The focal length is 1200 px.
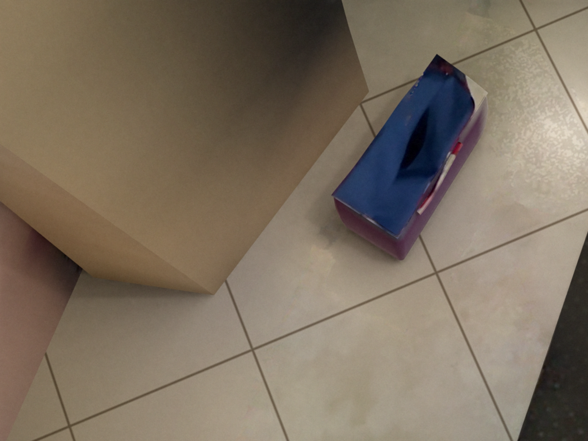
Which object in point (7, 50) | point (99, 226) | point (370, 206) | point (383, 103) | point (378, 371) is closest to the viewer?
point (7, 50)

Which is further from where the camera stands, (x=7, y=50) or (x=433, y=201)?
(x=433, y=201)

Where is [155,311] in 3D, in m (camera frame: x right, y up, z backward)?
(-0.292, -0.192, -2.529)

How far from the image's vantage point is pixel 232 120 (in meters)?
2.02

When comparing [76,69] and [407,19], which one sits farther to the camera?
[407,19]

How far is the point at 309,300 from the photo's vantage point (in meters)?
2.49

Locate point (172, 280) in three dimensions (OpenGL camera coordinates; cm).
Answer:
(-24.8, -12.3, -242.9)

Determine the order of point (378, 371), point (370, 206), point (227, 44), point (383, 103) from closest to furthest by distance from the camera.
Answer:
point (227, 44) → point (370, 206) → point (378, 371) → point (383, 103)

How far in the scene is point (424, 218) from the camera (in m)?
2.39

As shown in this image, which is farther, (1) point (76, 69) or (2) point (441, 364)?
(2) point (441, 364)

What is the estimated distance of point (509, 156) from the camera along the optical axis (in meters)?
2.52

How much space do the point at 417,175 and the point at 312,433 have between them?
22.35 inches

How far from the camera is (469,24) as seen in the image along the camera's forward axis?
2.62 m

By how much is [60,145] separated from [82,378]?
3.422 feet

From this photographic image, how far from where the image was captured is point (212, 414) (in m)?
2.45

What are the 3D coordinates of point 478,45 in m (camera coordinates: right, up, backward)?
(0.402, 0.381, -2.602)

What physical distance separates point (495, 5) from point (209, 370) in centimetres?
100.6

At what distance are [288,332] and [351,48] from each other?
0.60 metres

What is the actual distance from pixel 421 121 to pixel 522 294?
42.4 cm

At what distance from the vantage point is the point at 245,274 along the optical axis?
252.6cm

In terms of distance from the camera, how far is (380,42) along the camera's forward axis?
103.68 inches

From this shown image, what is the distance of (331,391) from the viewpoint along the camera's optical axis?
2.43 metres

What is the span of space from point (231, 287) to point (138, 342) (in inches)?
8.89
